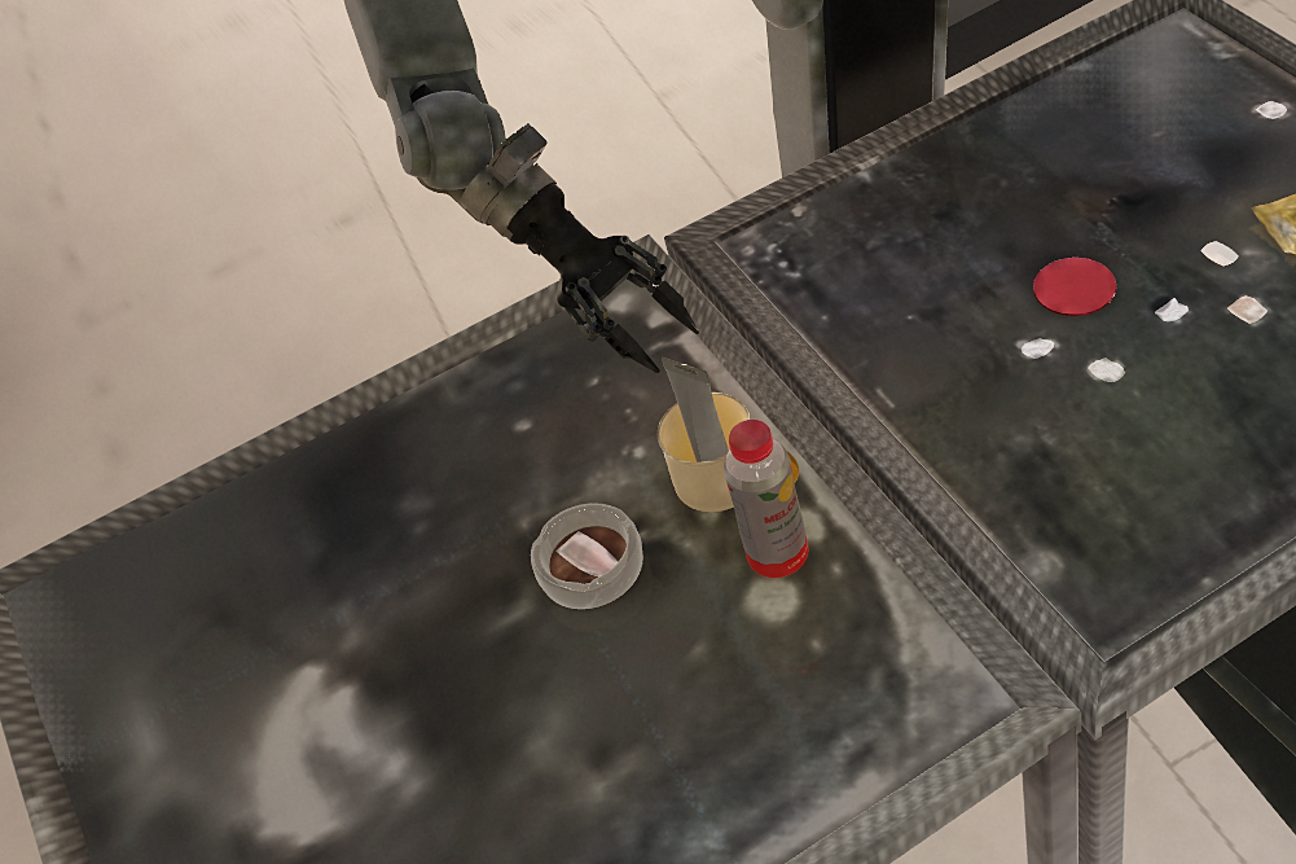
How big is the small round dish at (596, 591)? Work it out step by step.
Actual size ≈ 10.5 cm
Edges: (537, 581), (637, 531)
Apparent size = √((637 − 537)² + (581 − 531)²) = 112 px
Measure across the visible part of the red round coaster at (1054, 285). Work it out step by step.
Actual size ≈ 9.0 cm
Edges: (1033, 286), (1115, 286)
Apparent size = 1115 − 1033 = 82 px
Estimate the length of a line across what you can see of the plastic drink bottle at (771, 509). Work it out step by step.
Actual size ≈ 5.8 cm
Edges: (736, 518), (798, 503)
Apparent size = √((798 − 736)² + (518 − 503)²) = 64 px
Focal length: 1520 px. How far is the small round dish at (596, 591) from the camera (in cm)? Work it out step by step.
Distance from the camera = focal length × actual size ÷ apparent size = 1520 × 10.5 ÷ 112 = 142.5 cm
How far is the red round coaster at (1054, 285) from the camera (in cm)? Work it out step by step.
Distance from the camera = focal length × actual size ÷ apparent size = 1520 × 9.0 ÷ 82 = 166.8 cm
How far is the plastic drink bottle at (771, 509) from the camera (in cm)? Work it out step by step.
Distance from the camera = focal length × actual size ÷ apparent size = 1520 × 5.8 ÷ 64 = 137.8 cm
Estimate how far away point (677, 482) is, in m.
1.50
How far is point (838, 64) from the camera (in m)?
1.87
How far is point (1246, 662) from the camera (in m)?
1.63
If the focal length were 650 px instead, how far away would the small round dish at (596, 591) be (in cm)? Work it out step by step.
Distance from the camera = focal length × actual size ÷ apparent size = 650 × 10.5 ÷ 112 = 60.9 cm
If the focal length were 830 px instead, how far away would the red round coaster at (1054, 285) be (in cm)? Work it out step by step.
Distance from the camera = focal length × actual size ÷ apparent size = 830 × 9.0 ÷ 82 = 91.1 cm
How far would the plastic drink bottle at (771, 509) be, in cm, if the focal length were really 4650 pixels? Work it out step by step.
Distance from the camera = focal length × actual size ÷ apparent size = 4650 × 5.8 ÷ 64 = 421.4 cm
